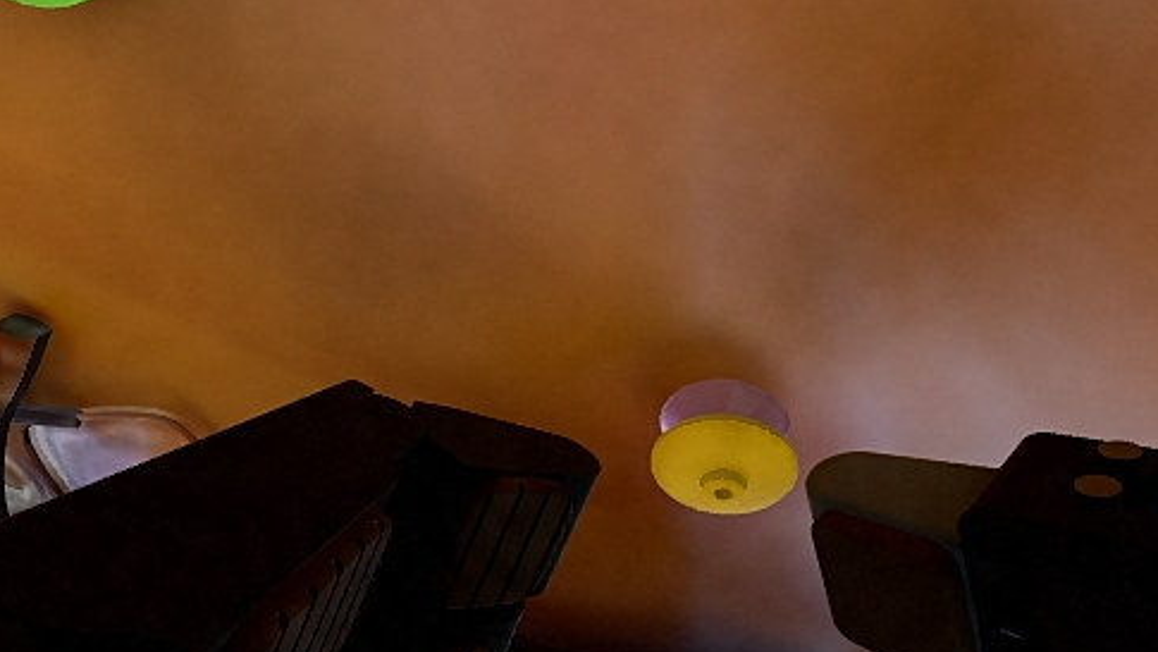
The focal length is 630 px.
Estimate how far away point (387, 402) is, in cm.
7.9
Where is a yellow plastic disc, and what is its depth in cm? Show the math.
Pixel: (715, 431)
Endpoints: (654, 446), (792, 446)
Apparent span = 792 - 654 = 138 px
Real span ≈ 2.2 cm
Distance from the camera = focal length × real span / apparent span = 630 × 2.2 / 138 = 10.0 cm
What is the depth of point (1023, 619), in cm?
6.7
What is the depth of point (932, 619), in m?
0.070
